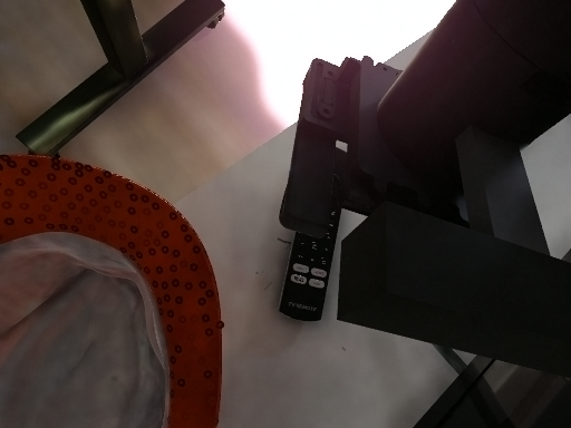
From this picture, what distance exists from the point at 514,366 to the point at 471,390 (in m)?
0.037

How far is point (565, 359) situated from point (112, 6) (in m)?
0.767

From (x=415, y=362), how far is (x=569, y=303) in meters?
0.264

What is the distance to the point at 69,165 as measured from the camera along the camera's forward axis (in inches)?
7.41

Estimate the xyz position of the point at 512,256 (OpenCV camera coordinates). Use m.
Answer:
(0.062, 0.012, 0.099)

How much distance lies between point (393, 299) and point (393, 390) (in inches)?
11.30

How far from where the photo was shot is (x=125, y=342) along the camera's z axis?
0.276 m

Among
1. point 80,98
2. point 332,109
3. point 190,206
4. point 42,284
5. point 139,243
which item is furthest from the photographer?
point 80,98

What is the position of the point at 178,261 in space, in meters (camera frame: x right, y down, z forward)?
(-0.059, 0.026, 0.200)

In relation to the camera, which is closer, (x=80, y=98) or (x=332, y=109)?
(x=332, y=109)

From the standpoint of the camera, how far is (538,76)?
11.6 cm

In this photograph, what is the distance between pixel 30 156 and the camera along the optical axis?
0.184 meters

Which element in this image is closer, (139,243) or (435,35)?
(435,35)

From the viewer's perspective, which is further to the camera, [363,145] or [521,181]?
[363,145]

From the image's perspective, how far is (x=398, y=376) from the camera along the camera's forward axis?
0.328 m

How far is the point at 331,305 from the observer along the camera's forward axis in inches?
12.76

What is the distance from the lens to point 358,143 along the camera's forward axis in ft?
0.488

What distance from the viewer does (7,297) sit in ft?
0.772

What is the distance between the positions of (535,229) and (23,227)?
237 mm

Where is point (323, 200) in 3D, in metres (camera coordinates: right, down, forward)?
(0.017, -0.006, 0.159)

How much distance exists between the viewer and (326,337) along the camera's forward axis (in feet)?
1.045

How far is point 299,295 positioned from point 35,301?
7.61 inches

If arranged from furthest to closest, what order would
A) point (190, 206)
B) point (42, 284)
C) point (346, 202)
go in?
point (190, 206), point (42, 284), point (346, 202)
